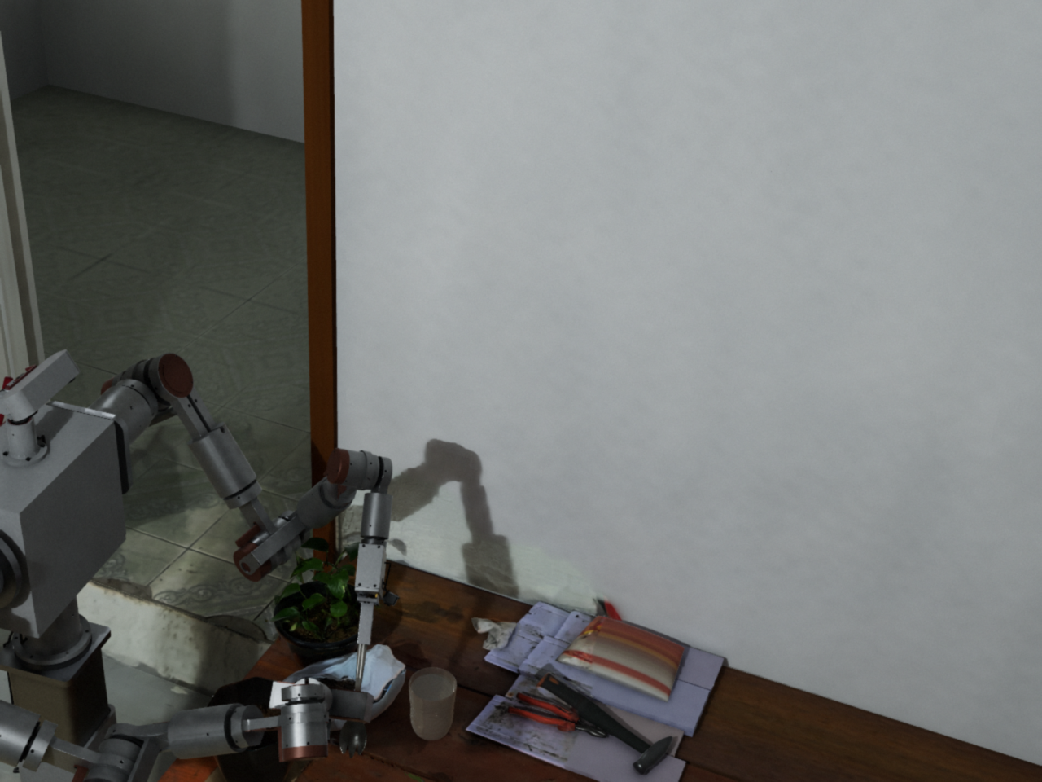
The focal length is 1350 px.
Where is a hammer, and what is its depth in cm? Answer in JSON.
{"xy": [558, 690], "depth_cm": 272.5}
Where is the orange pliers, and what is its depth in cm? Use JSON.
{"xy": [558, 712], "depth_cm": 269.5}
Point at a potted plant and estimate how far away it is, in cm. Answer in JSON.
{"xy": [334, 611], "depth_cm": 272.8}
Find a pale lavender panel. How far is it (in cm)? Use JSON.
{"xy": [680, 707], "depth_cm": 273.0}
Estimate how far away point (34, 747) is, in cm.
200.3
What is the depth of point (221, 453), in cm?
257.9
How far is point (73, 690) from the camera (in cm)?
242.6
